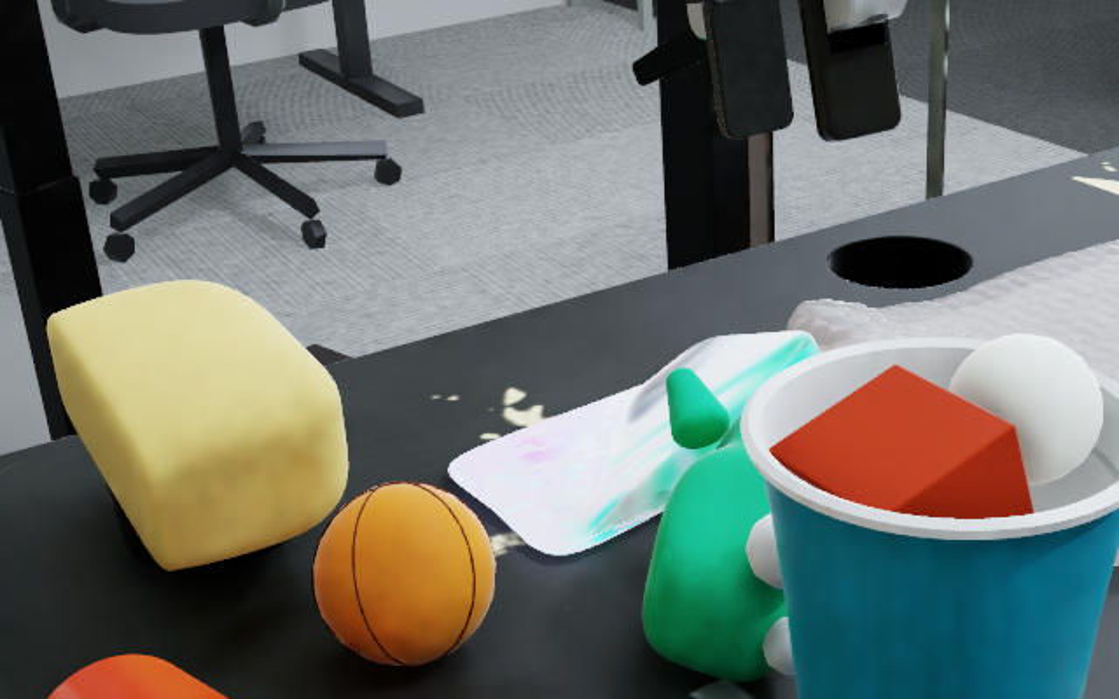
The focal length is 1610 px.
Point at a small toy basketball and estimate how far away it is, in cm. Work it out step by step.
Pixel: (418, 603)
Opposite edges: (362, 656), (445, 490)
Apparent size = √((445 - 362)² + (656 - 490)²) = 186 px
True size ≈ 5.9 cm
Depth = focal length · true size / apparent size = 1610 · 5.9 / 186 = 51.1 cm
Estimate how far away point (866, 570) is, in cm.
37.8
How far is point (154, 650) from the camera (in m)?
0.548
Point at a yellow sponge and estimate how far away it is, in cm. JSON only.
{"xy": [270, 467], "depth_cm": 53.1}
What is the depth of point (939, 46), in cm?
107.5
